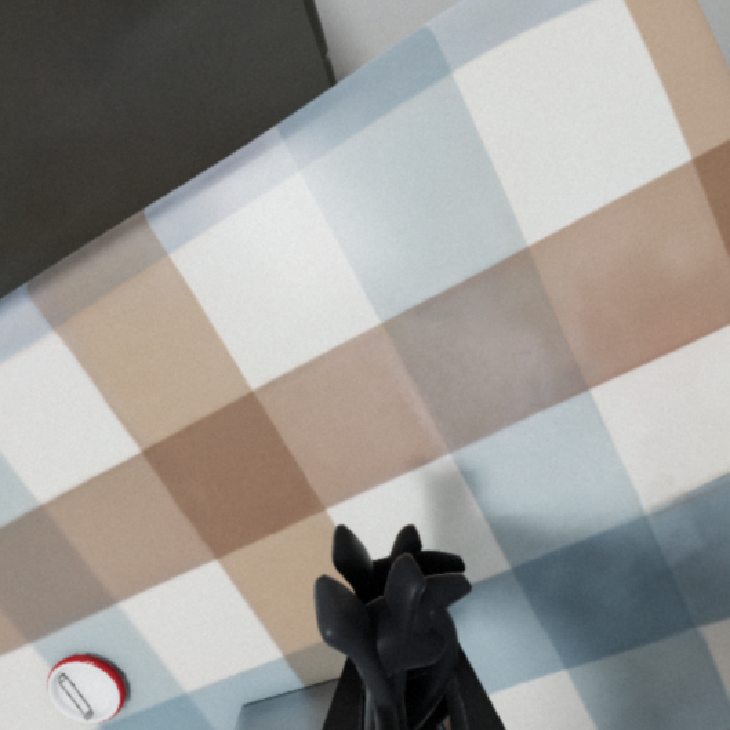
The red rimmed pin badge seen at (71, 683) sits 17.3 centimeters from the camera.
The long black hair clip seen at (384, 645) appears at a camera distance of 5.6 centimeters.
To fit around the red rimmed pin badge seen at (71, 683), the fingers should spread 4.3 centimeters.
